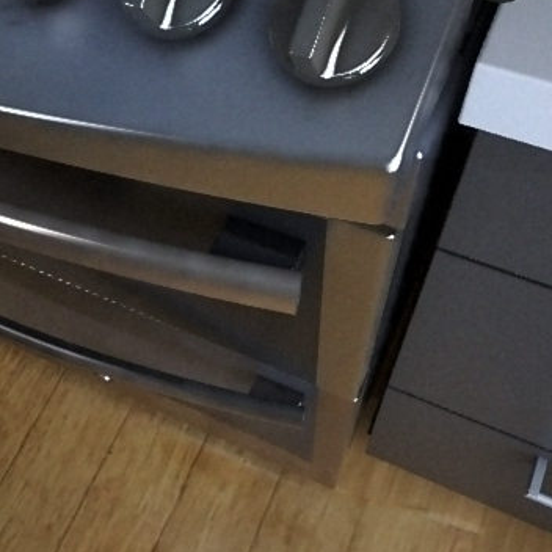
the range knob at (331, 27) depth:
0.262 m
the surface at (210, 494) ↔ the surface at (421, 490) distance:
0.321 m
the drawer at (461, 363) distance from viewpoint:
0.637 m
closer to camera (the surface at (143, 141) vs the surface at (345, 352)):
The surface at (143, 141)
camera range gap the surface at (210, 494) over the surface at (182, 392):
0.399 m
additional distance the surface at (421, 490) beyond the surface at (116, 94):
0.789 m
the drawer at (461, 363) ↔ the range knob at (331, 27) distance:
0.436 m
